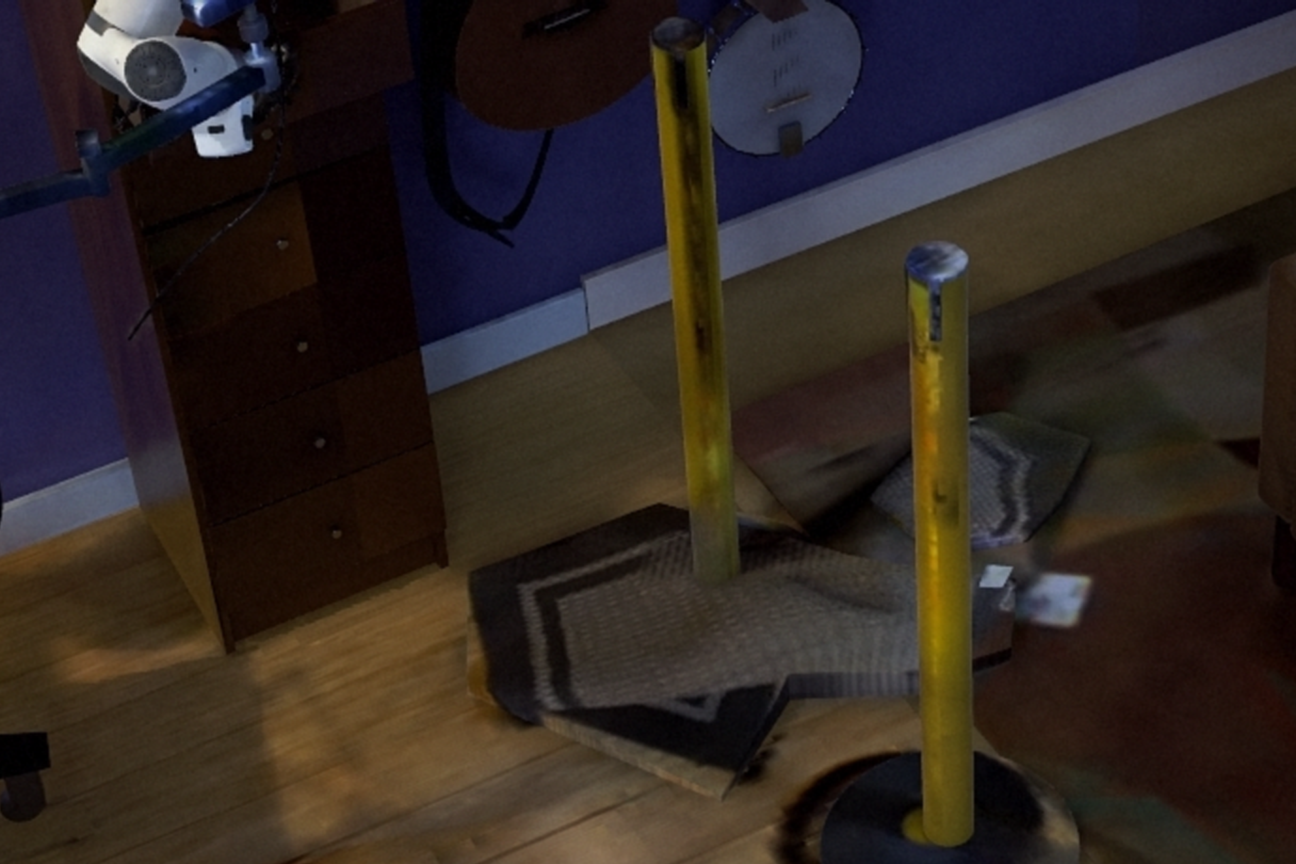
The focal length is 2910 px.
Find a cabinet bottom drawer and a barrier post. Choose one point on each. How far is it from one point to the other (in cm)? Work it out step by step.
Cabinet bottom drawer: at (257, 569), depth ≈ 423.7 cm
Barrier post: at (910, 834), depth ≈ 391.4 cm
Gap across the image ≈ 98.3 cm
Depth gap = 423.7 - 391.4 = 32.3 cm
Distance = sqrt(gap across the image^2 + depth gap^2) = sqrt(98.3^2 + 32.3^2) = 103.5 cm
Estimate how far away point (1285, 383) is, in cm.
396.3
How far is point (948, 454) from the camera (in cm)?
343.9
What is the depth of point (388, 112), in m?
4.414
